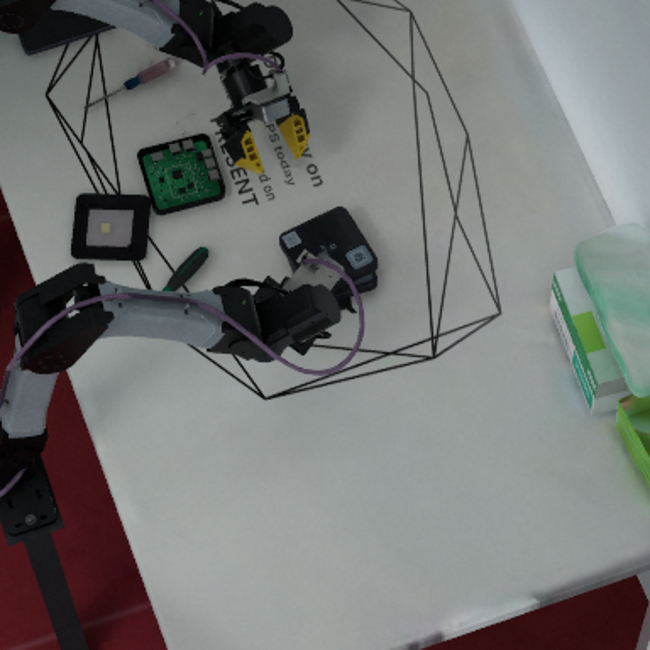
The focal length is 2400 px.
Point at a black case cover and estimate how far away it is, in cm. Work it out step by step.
Location: (124, 217)
Opposite edges: (72, 225), (148, 228)
Size in pixels = √((148 − 72)² + (228 − 225)²) = 76 px
Physical size ≈ 11.0 cm
Depth = focal length × physical size / size in pixels = 2400 × 11.0 / 76 = 347.4 cm
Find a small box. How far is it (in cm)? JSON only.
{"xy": [594, 408], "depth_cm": 332.0}
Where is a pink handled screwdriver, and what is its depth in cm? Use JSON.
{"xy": [148, 75], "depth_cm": 357.9}
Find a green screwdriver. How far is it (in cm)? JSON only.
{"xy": [176, 281], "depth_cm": 341.7}
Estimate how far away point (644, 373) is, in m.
3.21
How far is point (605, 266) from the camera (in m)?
3.23
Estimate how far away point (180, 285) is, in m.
3.42
